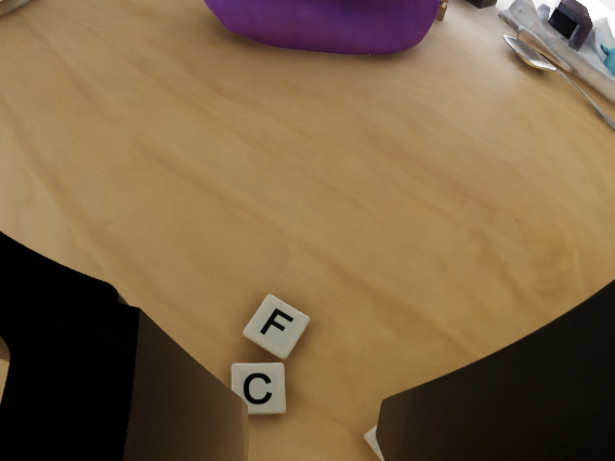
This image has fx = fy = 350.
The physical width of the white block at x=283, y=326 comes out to eighteen millimetres.
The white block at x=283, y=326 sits one hundred twenty-four millimetres from the camera.
